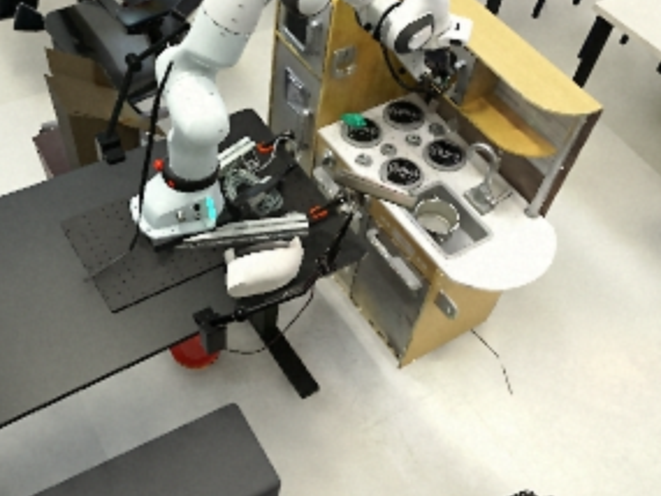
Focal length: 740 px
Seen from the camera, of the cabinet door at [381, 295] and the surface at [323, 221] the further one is the cabinet door at [381, 295].
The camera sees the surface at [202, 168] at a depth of 167 cm.
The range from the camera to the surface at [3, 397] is 152 cm.
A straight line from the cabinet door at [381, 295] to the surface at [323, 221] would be 58 cm long.
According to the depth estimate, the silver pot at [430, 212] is 226 cm from the camera.
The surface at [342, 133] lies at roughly 233 cm from the camera.
